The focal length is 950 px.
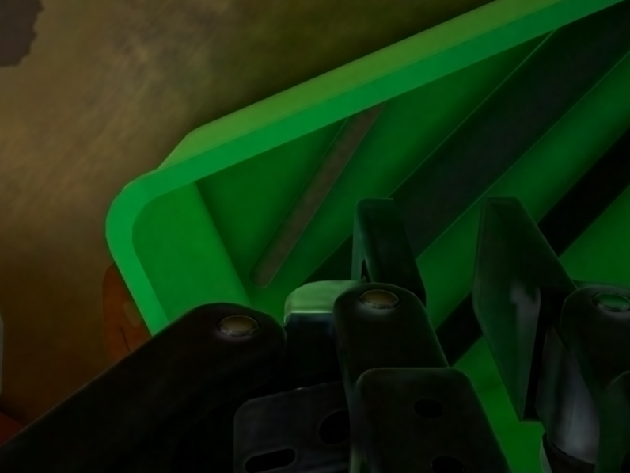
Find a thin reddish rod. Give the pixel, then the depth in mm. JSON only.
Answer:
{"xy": [298, 213], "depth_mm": 234}

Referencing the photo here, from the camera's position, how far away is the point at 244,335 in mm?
114

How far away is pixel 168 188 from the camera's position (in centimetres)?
16.5

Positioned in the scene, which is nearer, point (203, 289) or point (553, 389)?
point (553, 389)

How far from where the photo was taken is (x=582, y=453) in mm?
127

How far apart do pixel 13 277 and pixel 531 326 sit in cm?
15.6

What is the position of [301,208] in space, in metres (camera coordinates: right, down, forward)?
(-0.003, -0.007, 0.234)

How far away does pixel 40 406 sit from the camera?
0.257m

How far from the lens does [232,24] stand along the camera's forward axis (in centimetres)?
23.0

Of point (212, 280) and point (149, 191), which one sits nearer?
point (149, 191)

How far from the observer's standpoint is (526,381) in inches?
5.40

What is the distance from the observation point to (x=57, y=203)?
24.1 cm

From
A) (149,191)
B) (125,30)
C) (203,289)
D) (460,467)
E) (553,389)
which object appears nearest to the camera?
(460,467)

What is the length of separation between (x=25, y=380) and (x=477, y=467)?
194 millimetres

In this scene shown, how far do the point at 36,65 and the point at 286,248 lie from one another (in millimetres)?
76

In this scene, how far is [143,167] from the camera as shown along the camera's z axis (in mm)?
239

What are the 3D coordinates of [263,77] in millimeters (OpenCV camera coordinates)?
(-13, -39, 234)

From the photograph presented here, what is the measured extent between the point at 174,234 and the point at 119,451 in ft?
0.354
